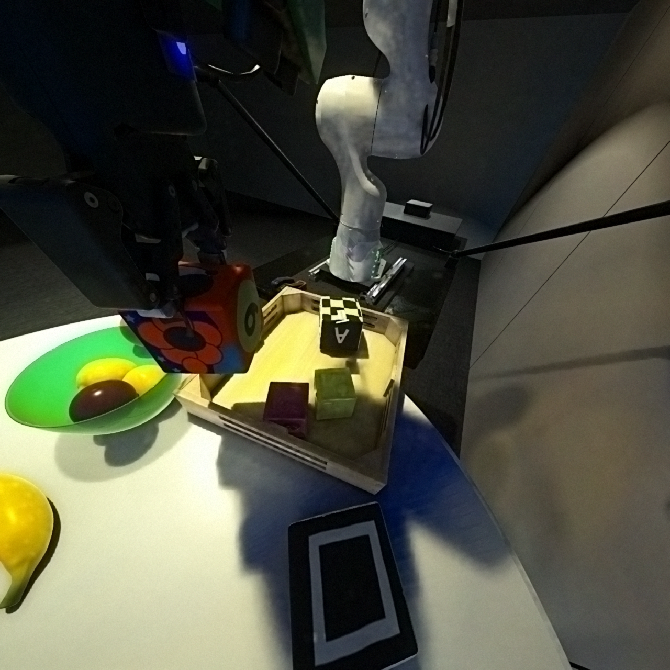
the magenta cube @ (290, 411) depth value:
26 cm
range to the point at (662, 516):
42 cm
est. distance the point at (467, 394) to the point at (148, 108):
201 cm
straight-line distance the point at (308, 404) to the point at (658, 266):
116 cm
3D distance between the light green cube @ (329, 385) and the point at (662, 516):
74 cm
deeper of the point at (148, 108) and the light green cube @ (329, 385):
the light green cube @ (329, 385)
viewer distance to the point at (524, 594):
20 cm
estimated depth of the point at (658, 266):
65 cm
